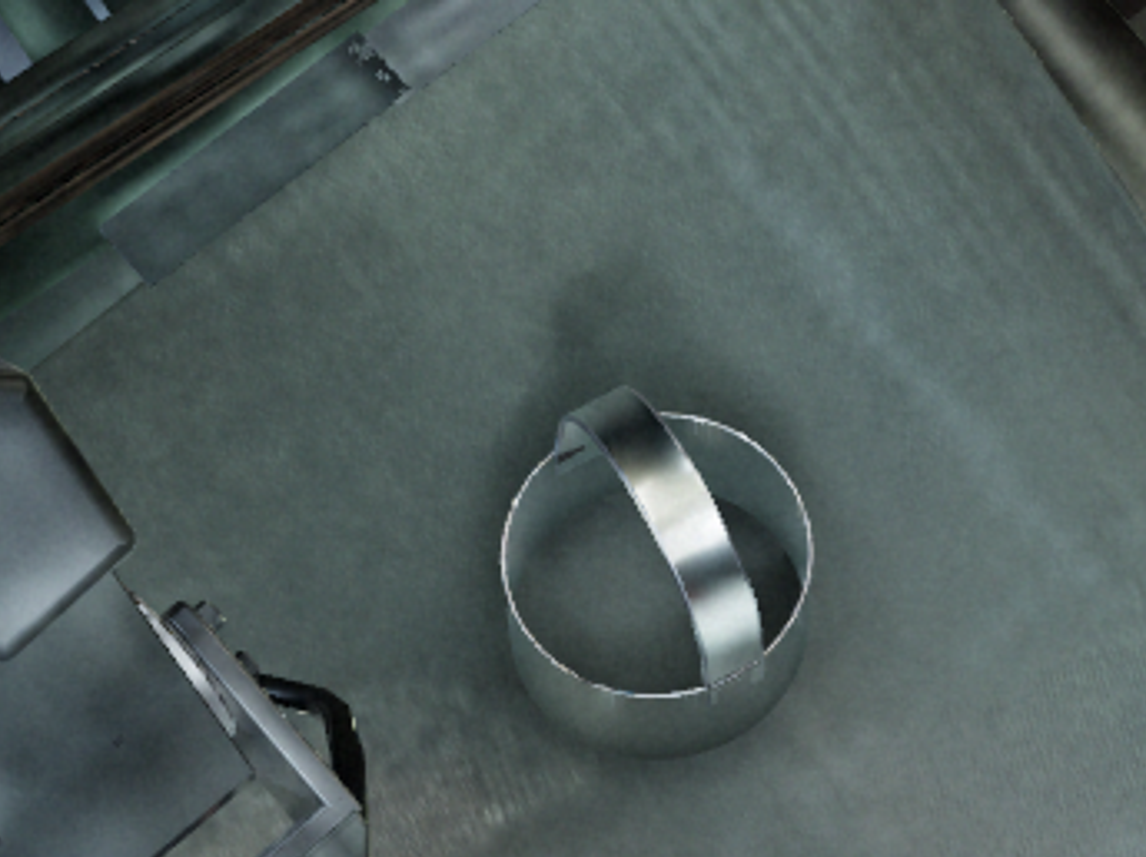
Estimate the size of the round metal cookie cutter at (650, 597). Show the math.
True span ≈ 6.4 cm
Edge pixels: (592, 746), (720, 422)
Span in the image = √((720 − 592)² + (746 − 422)²) = 348 px
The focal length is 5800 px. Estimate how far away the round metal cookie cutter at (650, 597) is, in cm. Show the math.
Depth = focal length × true span ÷ span in the image = 5800 × 6.4 ÷ 348 = 106.7 cm
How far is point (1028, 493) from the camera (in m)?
1.08
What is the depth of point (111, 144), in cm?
111.2
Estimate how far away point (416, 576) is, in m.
1.08
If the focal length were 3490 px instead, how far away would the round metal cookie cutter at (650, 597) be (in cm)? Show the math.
Depth = focal length × true span ÷ span in the image = 3490 × 6.4 ÷ 348 = 64.2 cm
